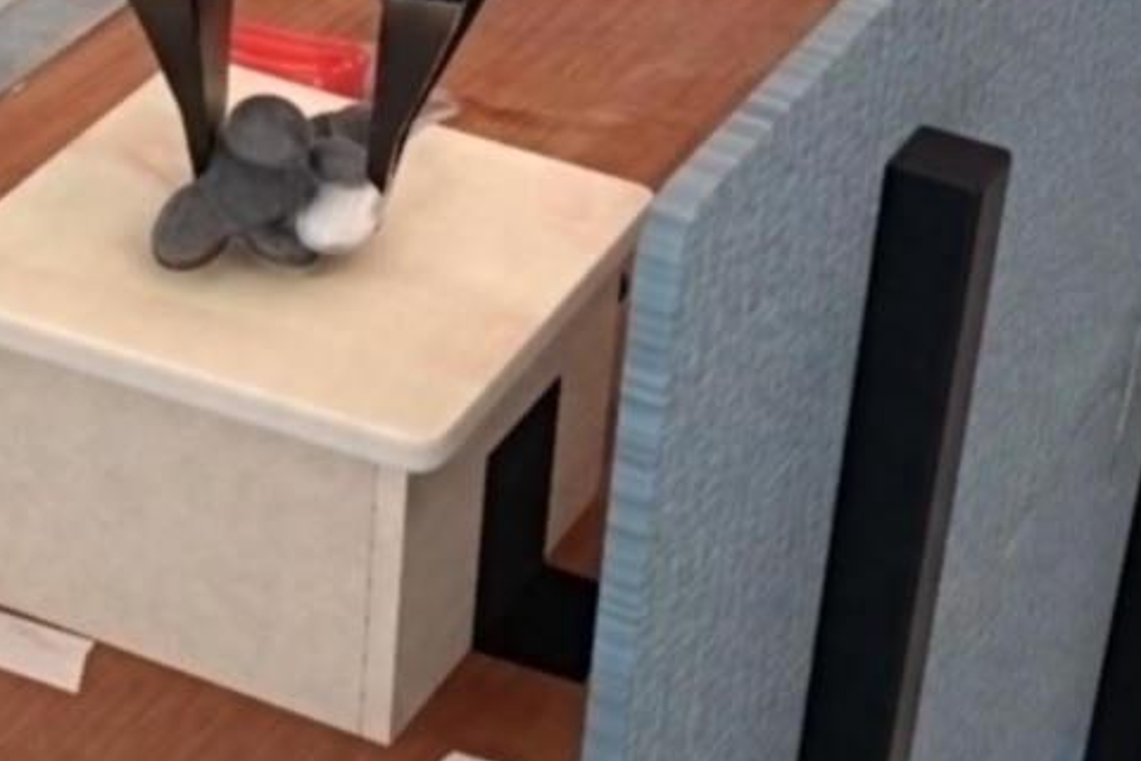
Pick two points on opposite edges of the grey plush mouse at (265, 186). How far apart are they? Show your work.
Real size ≈ 4.5 cm
Opposite edges: (259, 93), (271, 265)
Apparent size = sqrt((271 - 259)^2 + (265 - 93)^2) = 172 px
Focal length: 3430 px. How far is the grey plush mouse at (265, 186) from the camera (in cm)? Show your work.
Distance = focal length * real size / apparent size = 3430 * 4.5 / 172 = 89.7 cm
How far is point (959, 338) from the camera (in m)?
0.70
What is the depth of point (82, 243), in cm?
90.5
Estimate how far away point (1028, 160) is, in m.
0.81
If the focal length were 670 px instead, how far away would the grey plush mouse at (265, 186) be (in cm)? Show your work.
Distance = focal length * real size / apparent size = 670 * 4.5 / 172 = 17.5 cm
